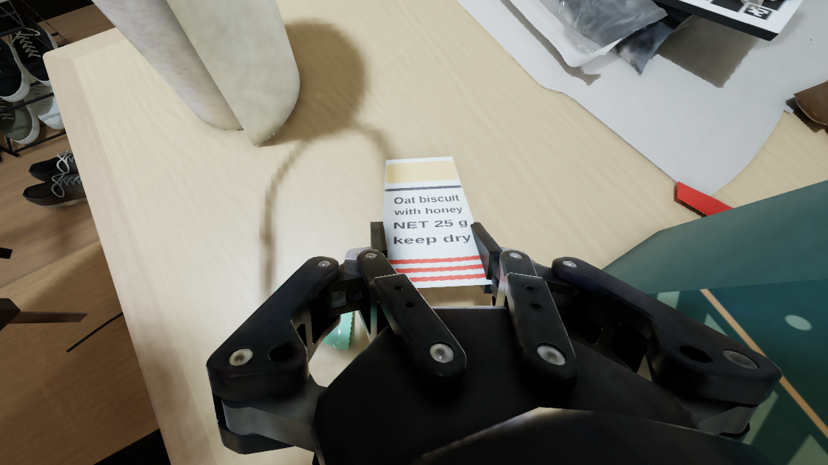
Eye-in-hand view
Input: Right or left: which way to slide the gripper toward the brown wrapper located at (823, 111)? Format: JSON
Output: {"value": "right"}
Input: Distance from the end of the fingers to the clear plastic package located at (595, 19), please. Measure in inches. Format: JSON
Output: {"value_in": 10.4}
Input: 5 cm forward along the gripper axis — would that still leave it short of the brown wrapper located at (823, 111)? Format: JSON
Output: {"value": true}
